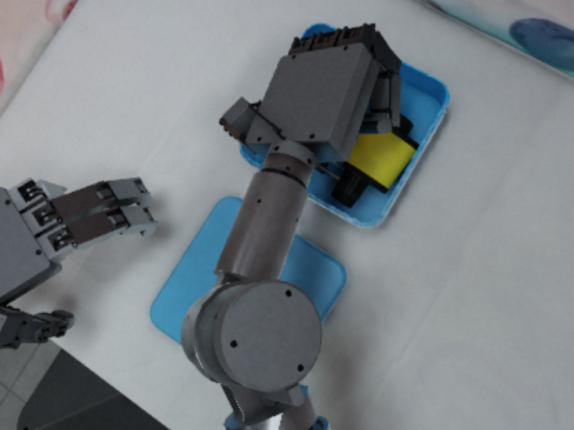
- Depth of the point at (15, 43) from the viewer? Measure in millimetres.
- Around 706 mm
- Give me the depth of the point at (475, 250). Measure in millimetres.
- Around 610 mm
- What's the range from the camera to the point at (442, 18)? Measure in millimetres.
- Around 648 mm
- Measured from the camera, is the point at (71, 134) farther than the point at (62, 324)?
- Yes
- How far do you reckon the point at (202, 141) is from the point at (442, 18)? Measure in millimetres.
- Around 339 mm
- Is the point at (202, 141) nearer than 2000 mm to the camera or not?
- Yes
